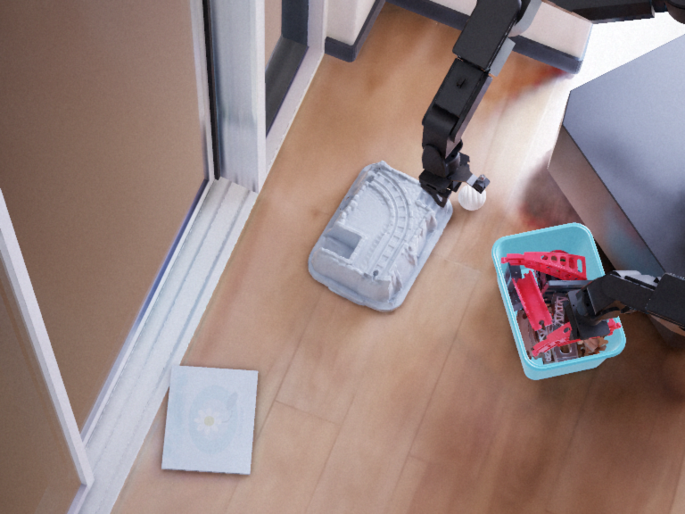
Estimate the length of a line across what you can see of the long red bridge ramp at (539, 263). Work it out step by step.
True size ≈ 18.2 cm
Edge pixels: (500, 259), (585, 269)
Size in the image = √((585 − 500)² + (269 − 259)²) = 86 px
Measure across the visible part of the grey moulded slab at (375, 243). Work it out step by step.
True size ≈ 30.7 cm
Edge pixels: (345, 297), (413, 177)
Size in the image = √((413 − 345)² + (297 − 177)²) = 138 px
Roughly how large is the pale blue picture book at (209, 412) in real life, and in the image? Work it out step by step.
True size ≈ 22.9 cm
Edge pixels: (205, 471), (213, 367)
Size in the image = √((213 − 205)² + (471 − 367)²) = 104 px
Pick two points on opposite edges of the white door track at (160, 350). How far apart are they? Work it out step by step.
True size ≈ 10.7 cm
Edge pixels: (136, 339), (180, 359)
Size in the image = √((180 − 136)² + (359 − 339)²) = 48 px
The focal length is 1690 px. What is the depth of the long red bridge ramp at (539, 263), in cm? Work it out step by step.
Distance = focal length × true size / size in the image = 1690 × 18.2 / 86 = 357.7 cm
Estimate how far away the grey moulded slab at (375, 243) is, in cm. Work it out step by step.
Distance = focal length × true size / size in the image = 1690 × 30.7 / 138 = 376.0 cm
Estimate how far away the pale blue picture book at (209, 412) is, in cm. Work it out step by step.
Distance = focal length × true size / size in the image = 1690 × 22.9 / 104 = 372.1 cm
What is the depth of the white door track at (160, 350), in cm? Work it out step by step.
Distance = focal length × true size / size in the image = 1690 × 10.7 / 48 = 376.7 cm
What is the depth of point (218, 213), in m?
3.762
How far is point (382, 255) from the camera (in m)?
3.653
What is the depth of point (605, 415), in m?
3.599
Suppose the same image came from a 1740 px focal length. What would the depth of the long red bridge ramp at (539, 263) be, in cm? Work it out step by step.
Distance = focal length × true size / size in the image = 1740 × 18.2 / 86 = 368.2 cm
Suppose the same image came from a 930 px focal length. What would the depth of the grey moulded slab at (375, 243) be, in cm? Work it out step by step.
Distance = focal length × true size / size in the image = 930 × 30.7 / 138 = 206.9 cm
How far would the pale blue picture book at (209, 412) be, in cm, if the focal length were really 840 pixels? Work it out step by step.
Distance = focal length × true size / size in the image = 840 × 22.9 / 104 = 185.0 cm
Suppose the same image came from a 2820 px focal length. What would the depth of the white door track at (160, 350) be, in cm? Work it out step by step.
Distance = focal length × true size / size in the image = 2820 × 10.7 / 48 = 628.6 cm
